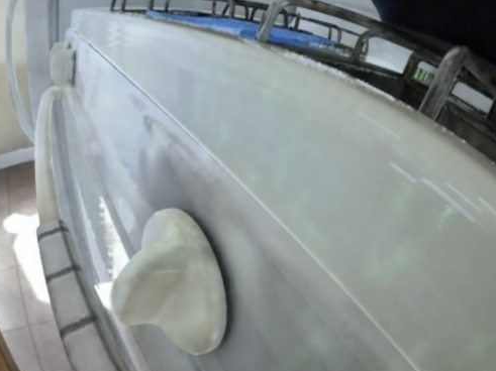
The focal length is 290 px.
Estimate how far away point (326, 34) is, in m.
0.584
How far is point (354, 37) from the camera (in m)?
0.532
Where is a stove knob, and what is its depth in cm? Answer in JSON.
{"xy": [171, 301], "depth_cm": 8.8}
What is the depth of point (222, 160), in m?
0.085
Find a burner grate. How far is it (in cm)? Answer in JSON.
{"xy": [296, 24], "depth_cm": 34.8}
